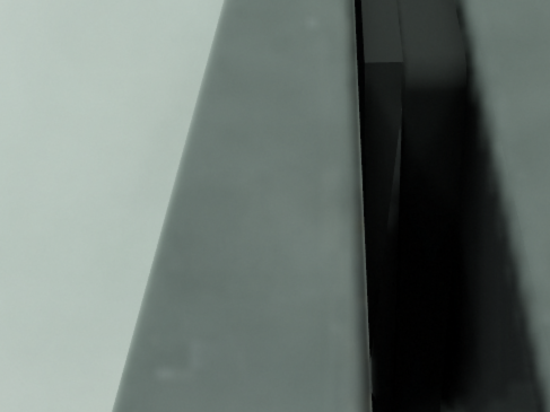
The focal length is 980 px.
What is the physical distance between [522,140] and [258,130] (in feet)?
0.035

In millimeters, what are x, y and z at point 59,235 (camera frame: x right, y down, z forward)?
(-63, 9, 289)

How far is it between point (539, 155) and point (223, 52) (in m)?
0.015

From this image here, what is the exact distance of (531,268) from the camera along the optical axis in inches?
1.31

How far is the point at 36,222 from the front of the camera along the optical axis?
0.935 ft

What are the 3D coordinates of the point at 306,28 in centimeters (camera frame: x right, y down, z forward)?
(0.1, -0.8, 4.6)

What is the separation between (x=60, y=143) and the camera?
268 mm

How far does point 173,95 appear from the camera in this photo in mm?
262

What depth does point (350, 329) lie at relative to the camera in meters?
0.032

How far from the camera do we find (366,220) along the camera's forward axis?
0.048 m

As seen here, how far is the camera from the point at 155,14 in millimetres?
245

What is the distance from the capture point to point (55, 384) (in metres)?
0.331

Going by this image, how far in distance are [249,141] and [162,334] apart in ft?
0.034

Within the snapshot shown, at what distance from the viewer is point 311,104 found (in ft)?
0.135

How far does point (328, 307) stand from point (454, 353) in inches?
0.85

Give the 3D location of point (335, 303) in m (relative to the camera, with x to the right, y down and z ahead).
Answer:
(0.002, 0.003, 0.032)
